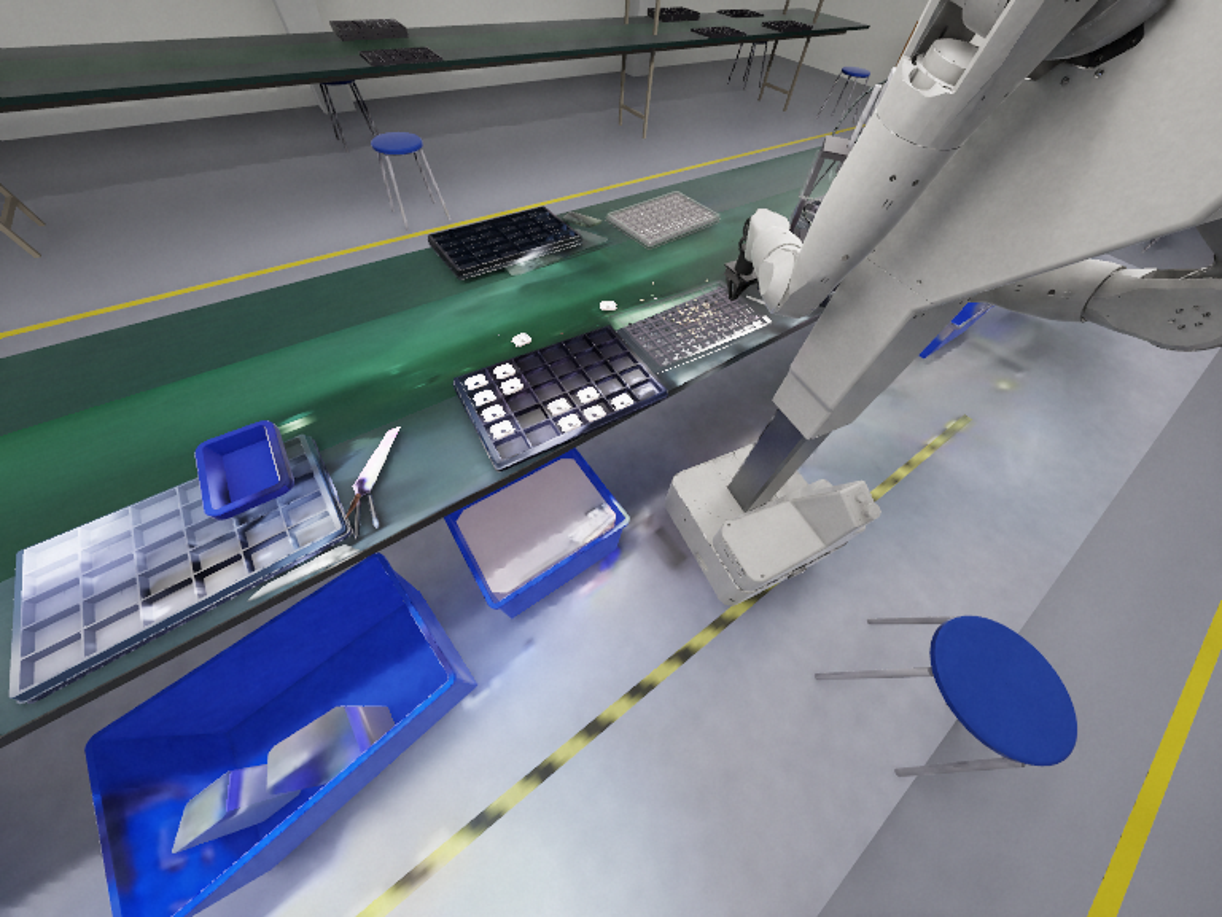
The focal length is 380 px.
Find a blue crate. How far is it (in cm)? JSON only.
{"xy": [315, 656], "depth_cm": 121.8}
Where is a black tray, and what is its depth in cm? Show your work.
Location: (584, 370)
Endpoints: (474, 425), (636, 354)
Apparent span = sqrt((636 - 474)^2 + (425 - 354)^2) = 177 px
Actual span: about 47.1 cm
Depth = focal length * actual span / apparent span = 380 * 47.1 / 177 = 101.1 cm
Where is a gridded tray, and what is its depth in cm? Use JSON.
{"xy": [651, 358], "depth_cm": 105.5}
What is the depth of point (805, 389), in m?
0.934
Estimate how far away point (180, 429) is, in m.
0.864
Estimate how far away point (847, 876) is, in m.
1.062
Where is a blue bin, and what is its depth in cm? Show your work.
Location: (557, 580)
Endpoints: (471, 571), (612, 496)
Apparent span = sqrt((612 - 471)^2 + (571 - 496)^2) = 160 px
Actual span: about 51.9 cm
Depth = focal length * actual span / apparent span = 380 * 51.9 / 160 = 123.3 cm
